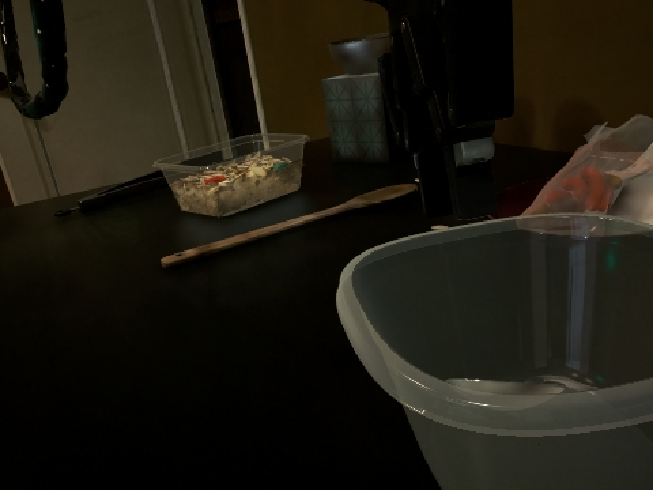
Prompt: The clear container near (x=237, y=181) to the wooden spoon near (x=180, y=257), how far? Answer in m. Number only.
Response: 0.171

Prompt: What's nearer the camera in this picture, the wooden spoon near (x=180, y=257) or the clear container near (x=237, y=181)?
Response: wooden spoon

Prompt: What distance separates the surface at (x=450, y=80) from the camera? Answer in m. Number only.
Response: 0.266

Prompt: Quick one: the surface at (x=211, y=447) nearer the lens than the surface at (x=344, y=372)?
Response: yes

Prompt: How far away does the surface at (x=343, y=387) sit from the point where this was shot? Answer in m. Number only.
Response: 0.354

